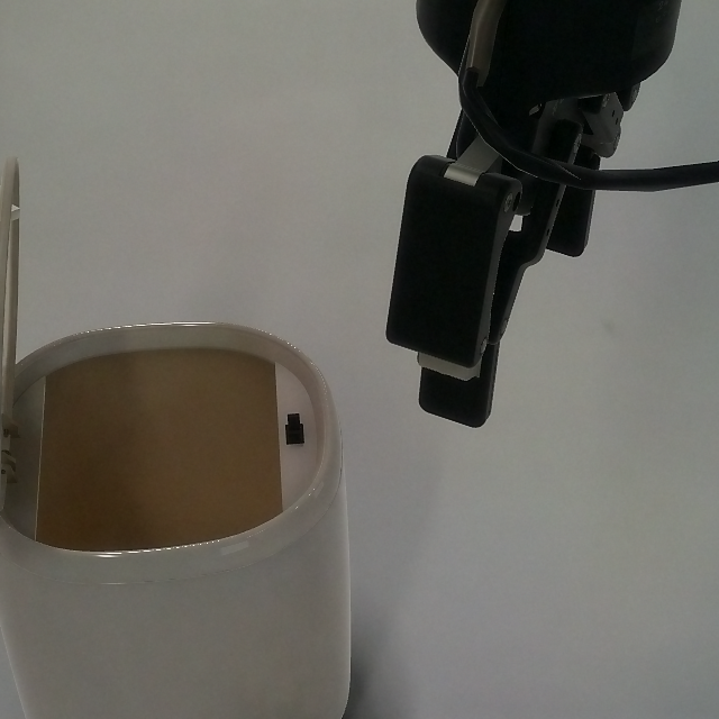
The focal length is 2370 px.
camera to the point at (658, 604) distance pls
Measure in centimeters. Roughly is fine. Tell me briefly.
=> The depth is 97 cm.
quick q: the point at (306, 467) under 150 cm from the cam?
=> Yes
In this image, which is closer: the point at (474, 509) or the point at (263, 78)? Tell me briefly.
=> The point at (474, 509) is closer to the camera.
